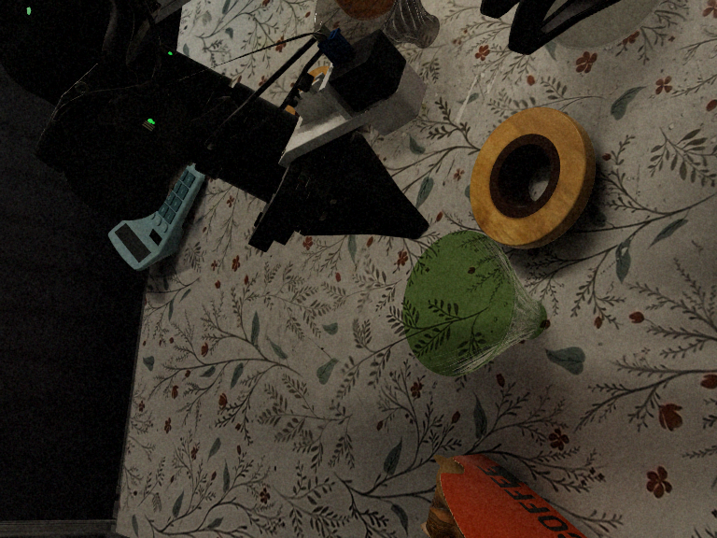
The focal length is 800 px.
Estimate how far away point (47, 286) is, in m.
1.04
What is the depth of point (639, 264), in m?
0.52
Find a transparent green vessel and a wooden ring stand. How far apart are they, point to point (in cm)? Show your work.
Transparent green vessel: pixel (465, 275), depth ≈ 55.9 cm
Wooden ring stand: pixel (525, 144), depth ≈ 57.2 cm
Gap in the image plane ≈ 10.4 cm
Depth gap = 57.2 - 55.9 = 1.3 cm
Distance = √(gap in the image plane² + depth gap²) = √(10.4² + 1.3²) = 10.5 cm
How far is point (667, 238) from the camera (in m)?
0.51
